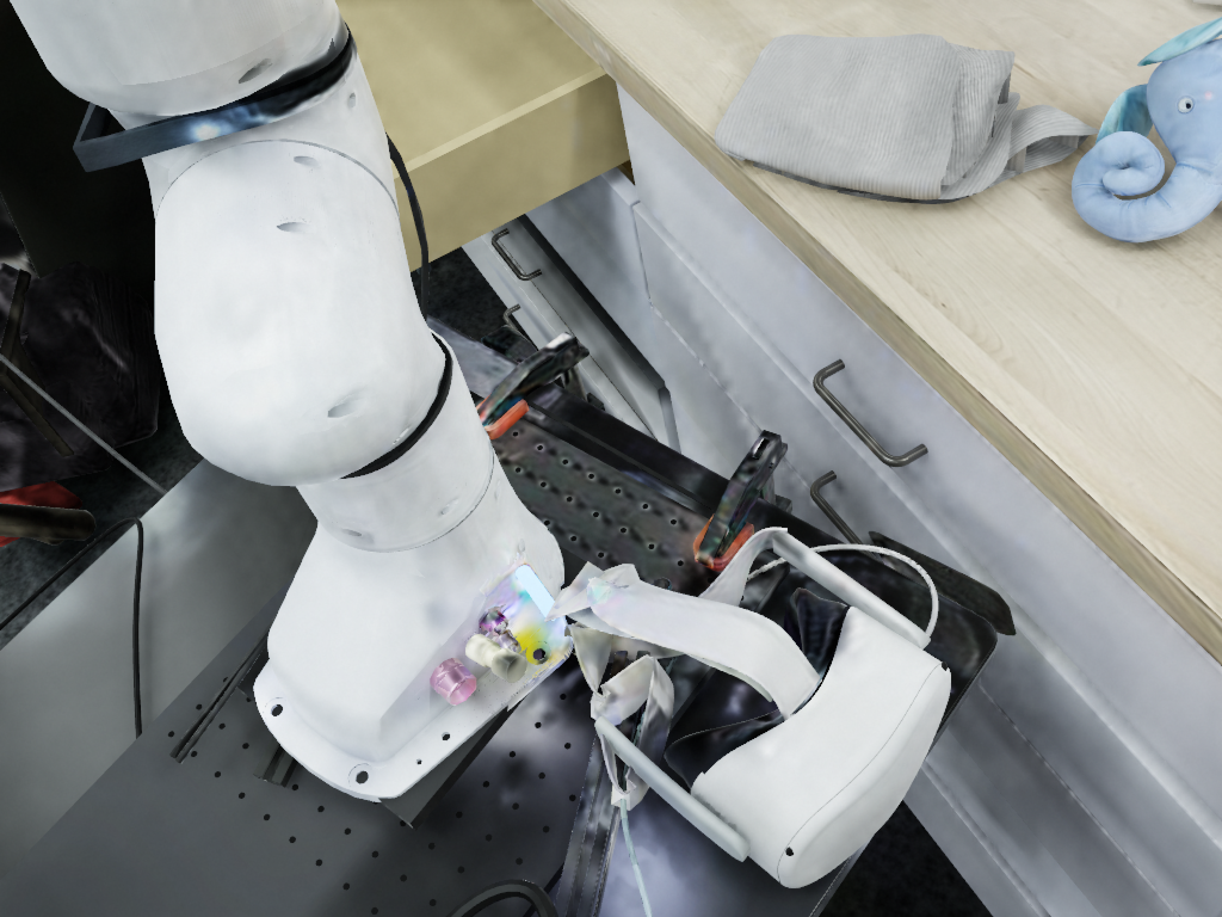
- Please estimate the real-world length of the grey folded cloth at column 898, row 129, taking its longest visible dimension. Report lengths in millimeters.
- Physically, the grey folded cloth at column 898, row 129 is about 256 mm in length.
- depth from camera for the headset at column 858, row 683
Report lengths in millimeters.
- The estimated depth of the headset at column 858, row 683 from the camera is 704 mm.
- Camera distance of the grey folded cloth at column 898, row 129 (millimeters)?
- The distance from the camera to the grey folded cloth at column 898, row 129 is 883 mm.
